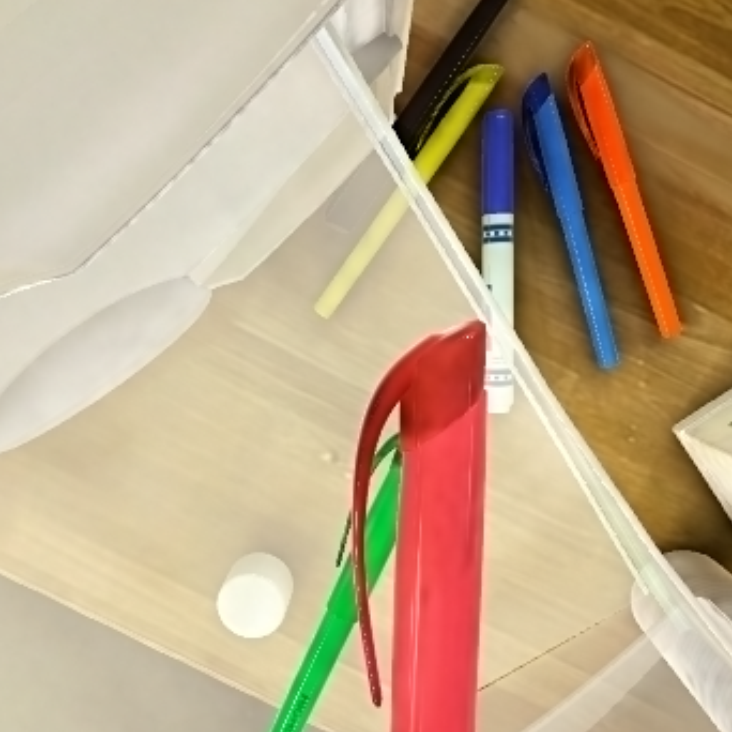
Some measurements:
> Ranking the orange marker seen at column 658, row 290 and the surface at column 416, row 688 by distance from the camera, which comes out farther?
orange marker seen at column 658, row 290
> depth of the green pen seen at column 330, row 632
I need it in centimetres.
20.1
> What's the z-distance of the blue marker seen at column 598, row 313 from the camera (centimetres)?
32.6
> Please tell me the depth of the surface at column 703, row 401 as seen from the camera. I need it in centimetres.
33.9
> Give me the depth of the surface at column 662, row 418. I need it in centimetres.
34.1
> Which sits further from the lens, the surface at column 662, row 86 or the surface at column 358, row 461?
surface at column 662, row 86
> Depth of the surface at column 570, row 225 from the viewer (centimetres)?
32.2
> How far back from the lens is the surface at column 636, row 433 (centimetres)?
34.2
